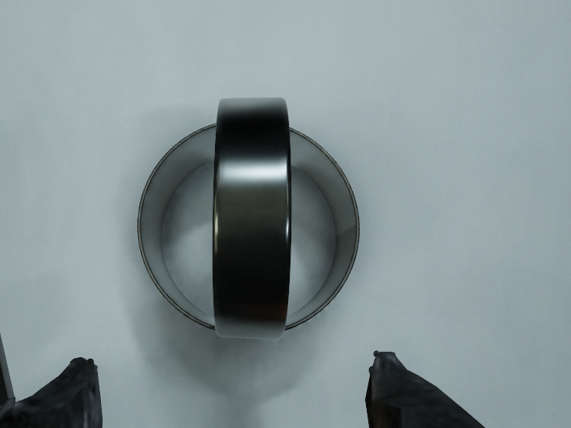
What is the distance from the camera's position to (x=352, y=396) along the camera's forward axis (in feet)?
0.550

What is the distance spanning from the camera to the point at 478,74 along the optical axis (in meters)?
0.184

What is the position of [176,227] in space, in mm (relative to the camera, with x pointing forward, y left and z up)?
(171, 34, -4)

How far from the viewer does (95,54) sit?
0.581 feet

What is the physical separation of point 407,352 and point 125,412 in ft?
0.278

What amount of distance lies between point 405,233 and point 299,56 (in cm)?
6.7

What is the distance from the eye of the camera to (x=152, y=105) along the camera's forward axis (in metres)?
0.176

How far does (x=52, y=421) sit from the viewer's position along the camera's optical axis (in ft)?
0.272

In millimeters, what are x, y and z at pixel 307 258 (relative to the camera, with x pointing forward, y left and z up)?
(172, -6, -13)

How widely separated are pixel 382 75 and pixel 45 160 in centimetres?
11.3

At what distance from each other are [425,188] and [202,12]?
94 millimetres

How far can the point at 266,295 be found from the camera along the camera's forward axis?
0.100 m

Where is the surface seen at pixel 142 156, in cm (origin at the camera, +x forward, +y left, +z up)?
(17.3, 4.6, 1.8)

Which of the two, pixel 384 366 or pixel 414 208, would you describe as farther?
pixel 414 208

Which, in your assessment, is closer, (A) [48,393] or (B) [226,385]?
(A) [48,393]

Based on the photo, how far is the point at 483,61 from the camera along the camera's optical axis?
18.5 cm

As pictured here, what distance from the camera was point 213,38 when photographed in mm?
180

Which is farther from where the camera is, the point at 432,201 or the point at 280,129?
the point at 432,201

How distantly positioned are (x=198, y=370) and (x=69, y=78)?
0.102 meters

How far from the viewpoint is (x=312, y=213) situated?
17.4 centimetres
